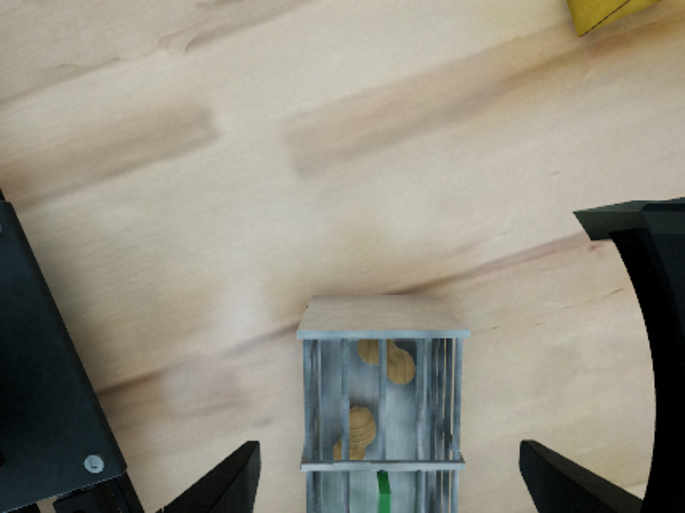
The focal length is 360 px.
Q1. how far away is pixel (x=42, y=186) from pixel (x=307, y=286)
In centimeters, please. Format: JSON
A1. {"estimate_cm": 13.3}

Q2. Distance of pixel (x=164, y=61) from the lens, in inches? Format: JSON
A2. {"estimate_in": 6.5}

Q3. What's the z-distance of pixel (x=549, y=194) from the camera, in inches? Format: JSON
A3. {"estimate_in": 6.7}

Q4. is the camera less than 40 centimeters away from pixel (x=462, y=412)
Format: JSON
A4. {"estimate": true}

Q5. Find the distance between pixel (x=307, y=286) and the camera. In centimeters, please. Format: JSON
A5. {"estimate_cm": 17.6}

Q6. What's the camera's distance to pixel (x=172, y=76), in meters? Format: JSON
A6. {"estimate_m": 0.165}

